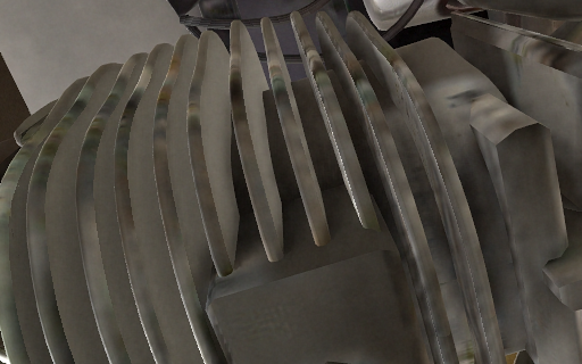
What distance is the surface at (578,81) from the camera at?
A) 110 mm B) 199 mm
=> A
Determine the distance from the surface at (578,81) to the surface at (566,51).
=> 10 mm
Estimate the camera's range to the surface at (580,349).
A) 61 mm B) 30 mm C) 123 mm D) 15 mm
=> C
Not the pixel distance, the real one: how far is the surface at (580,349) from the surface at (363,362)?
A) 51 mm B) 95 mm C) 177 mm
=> A
